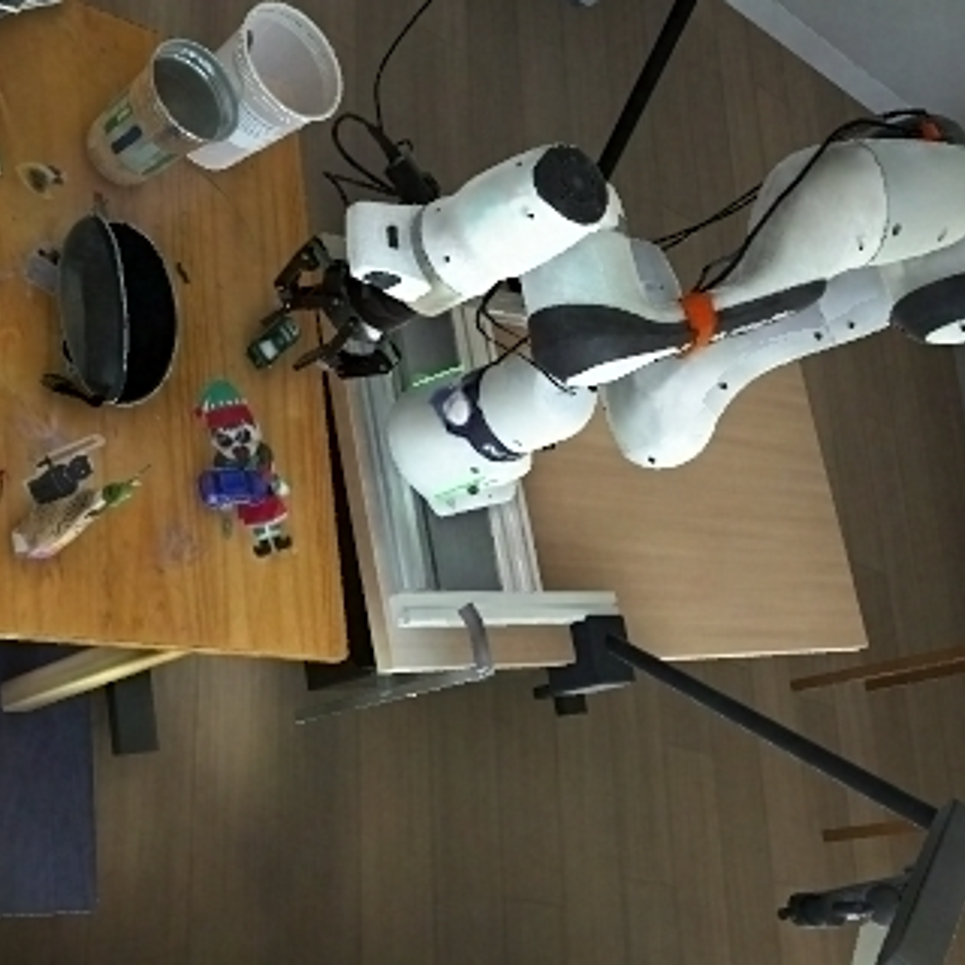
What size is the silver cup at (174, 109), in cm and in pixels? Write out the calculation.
Actual size ~ 14.3 cm
Endpoints: (107, 177), (221, 63)
Apparent size = sqrt((221 - 107)**2 + (177 - 63)**2) = 161 px
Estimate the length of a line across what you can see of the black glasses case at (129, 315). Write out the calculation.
Actual size ~ 10.5 cm
Endpoints: (57, 304), (180, 323)
Apparent size = sqrt((180 - 57)**2 + (323 - 304)**2) = 124 px
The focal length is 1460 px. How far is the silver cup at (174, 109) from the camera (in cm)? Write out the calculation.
Distance from the camera = focal length * actual size / apparent size = 1460 * 14.3 / 161 = 129.7 cm
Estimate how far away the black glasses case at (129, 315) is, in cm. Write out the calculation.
Distance from the camera = focal length * actual size / apparent size = 1460 * 10.5 / 124 = 123.6 cm
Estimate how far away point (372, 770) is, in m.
2.608
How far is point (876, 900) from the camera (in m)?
1.080
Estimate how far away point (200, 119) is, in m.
1.311
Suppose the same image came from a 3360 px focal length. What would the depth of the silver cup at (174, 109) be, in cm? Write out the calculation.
Distance from the camera = focal length * actual size / apparent size = 3360 * 14.3 / 161 = 298.4 cm
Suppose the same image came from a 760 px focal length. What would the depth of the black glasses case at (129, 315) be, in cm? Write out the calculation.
Distance from the camera = focal length * actual size / apparent size = 760 * 10.5 / 124 = 64.4 cm
